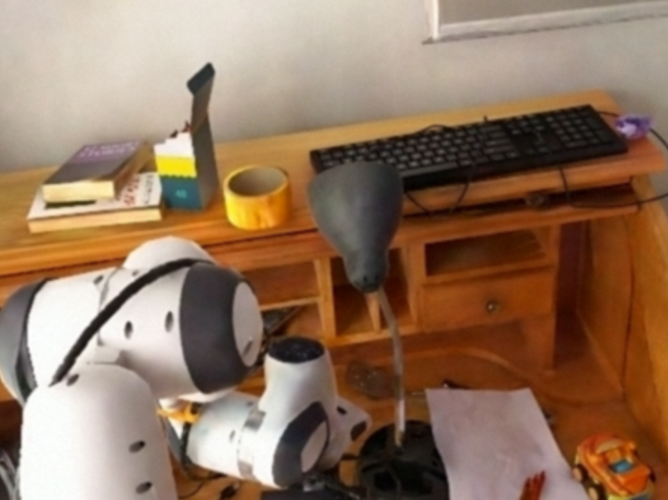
- How far off is the surface at [343, 490] from whoever took this picture, in meters? A rough figure will do. Format: JSON
- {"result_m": 1.2}
- Where along the depth axis is the orange toy car near [611, 478], counting from the camera, in meters? A rough figure will do. Format: JSON
- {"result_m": 1.4}
- Judging from the image, how far is the black keyboard near [570, 141] from the white paper sheet near [479, 431], in meters? A rough figure will do. Format: JSON
- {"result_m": 0.5}
- The surface at [269, 453] to the yellow tape roll near [262, 207], how far, in meters? A rough figure will do. Format: JSON
- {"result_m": 0.3}
- Give the depth of the black keyboard near [570, 141] relative to the camera. (Unit: meters) A rough figure will do. Format: JSON
- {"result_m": 1.4}
- Tell me how far into the scene the books near [70, 180] sits, measured from the camera. (Unit: meters) A rough figure will do. Format: JSON
- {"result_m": 1.3}
- How far away does the grey desk lamp near [355, 228] sit from the point where this was shot, in meters? A rough figure will do. Format: JSON
- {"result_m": 1.2}
- What distance separates the yellow tape roll near [262, 207] from the camera, in meters? A rough figure will do. Format: JSON
- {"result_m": 1.3}
